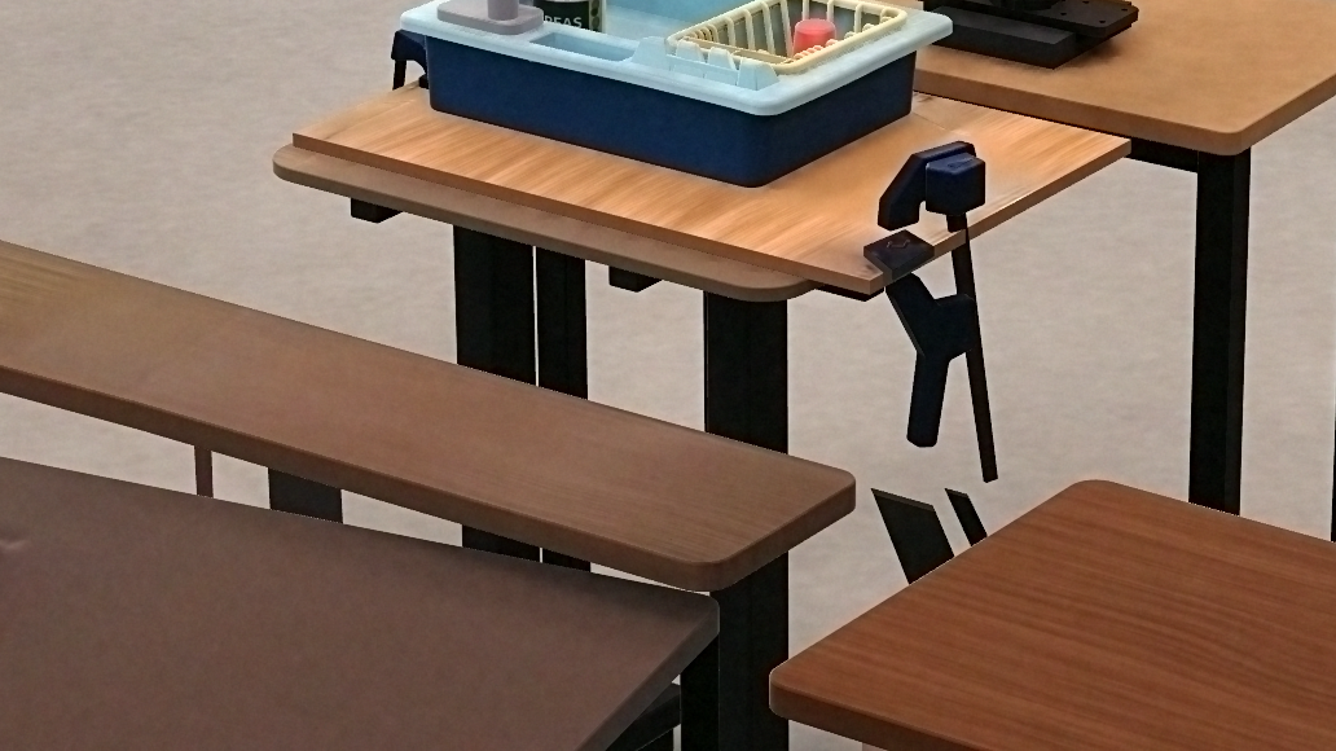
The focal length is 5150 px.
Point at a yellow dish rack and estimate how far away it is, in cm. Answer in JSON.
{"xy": [836, 47], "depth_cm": 426.9}
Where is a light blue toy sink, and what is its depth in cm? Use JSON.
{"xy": [496, 53], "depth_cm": 433.1}
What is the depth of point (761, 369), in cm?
428.9
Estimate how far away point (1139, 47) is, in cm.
464.0
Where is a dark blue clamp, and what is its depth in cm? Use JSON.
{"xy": [922, 179], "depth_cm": 407.6}
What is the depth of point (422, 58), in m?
4.44
